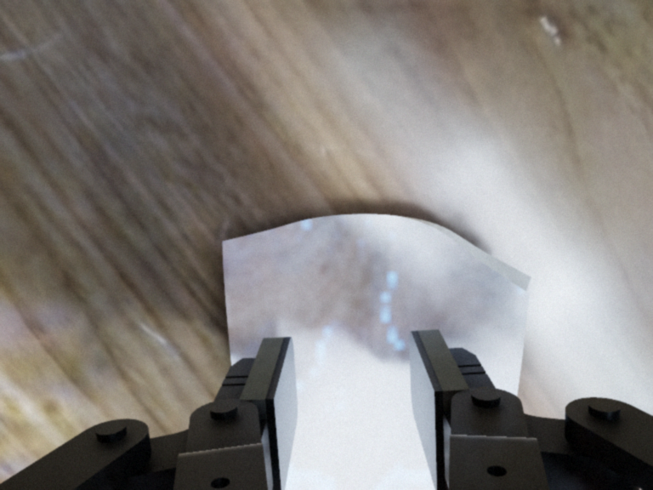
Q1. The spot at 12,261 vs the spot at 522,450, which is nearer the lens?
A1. The spot at 522,450

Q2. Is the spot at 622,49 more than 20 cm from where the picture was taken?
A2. No

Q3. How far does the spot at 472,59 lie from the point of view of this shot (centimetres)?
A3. 16.9 cm

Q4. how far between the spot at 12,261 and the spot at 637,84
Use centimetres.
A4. 17.8 cm

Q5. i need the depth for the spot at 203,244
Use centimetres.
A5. 18.1 cm

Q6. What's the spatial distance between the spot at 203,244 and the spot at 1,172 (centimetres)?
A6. 5.9 cm

